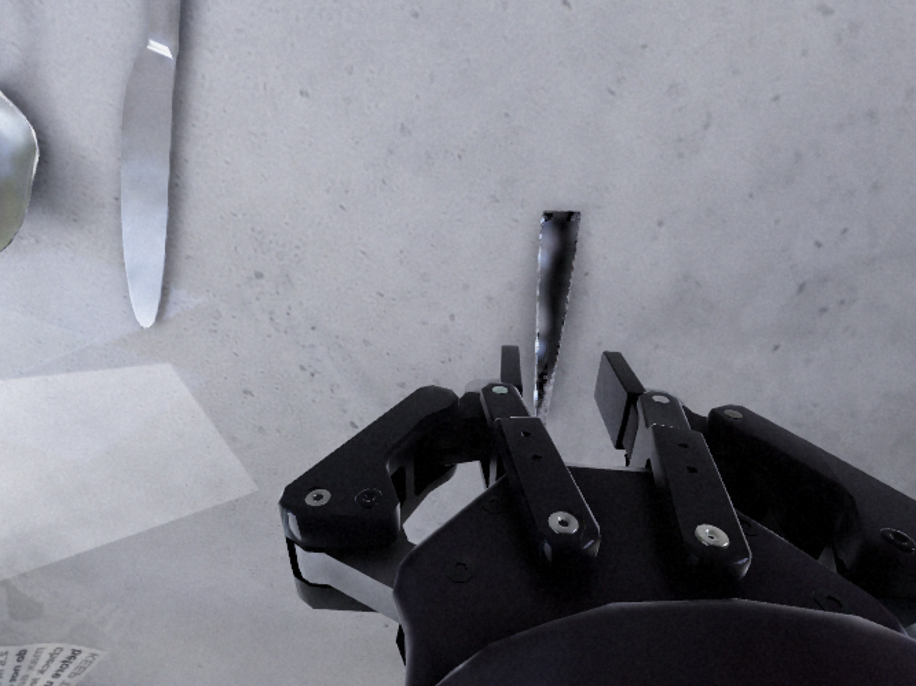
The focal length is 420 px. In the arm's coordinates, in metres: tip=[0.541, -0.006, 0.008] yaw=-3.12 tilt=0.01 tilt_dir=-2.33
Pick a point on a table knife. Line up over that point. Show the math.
Table knife: pixel (156, 129)
Spot straight below the gripper: (549, 348)
Error right in the image: about -0.166 m
Error up in the image: about 0.082 m
Image right, in the arm's axes = (cos(yaw), sin(yaw)) = (cos(-3.12), sin(-3.12)) = (-1.000, -0.022)
Image up, in the arm's axes = (-sin(yaw), cos(yaw)) = (0.022, -1.000)
Move = error right * image right + error up * image up = -0.166 * (-1.000, -0.022) + 0.082 * (0.022, -1.000) = (0.168, -0.078) m
New position = tip + move = (0.541, -0.006) + (0.168, -0.078) = (0.709, -0.084) m
Distance to move = sqrt(0.168^2 + (-0.078)^2) = 0.185 m
Lined up before the move (within 0.02 m)? 0.185 >= 0.02, so no
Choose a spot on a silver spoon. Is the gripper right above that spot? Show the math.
Silver spoon: pixel (3, 147)
Spot straight below the gripper: (549, 348)
Error right in the image: about -0.237 m
Error up in the image: about 0.073 m
Image right, in the arm's axes = (cos(yaw), sin(yaw)) = (cos(-3.12), sin(-3.12)) = (-1.000, -0.022)
Image up, in the arm's axes = (-sin(yaw), cos(yaw)) = (0.022, -1.000)
Move = error right * image right + error up * image up = -0.237 * (-1.000, -0.022) + 0.073 * (0.022, -1.000) = (0.239, -0.068) m
New position = tip + move = (0.541, -0.006) + (0.239, -0.068) = (0.780, -0.074) m
Distance to move = sqrt(0.239^2 + (-0.068)^2) = 0.248 m
Lined up (within 0.02 m)? 0.248 >= 0.02, so no
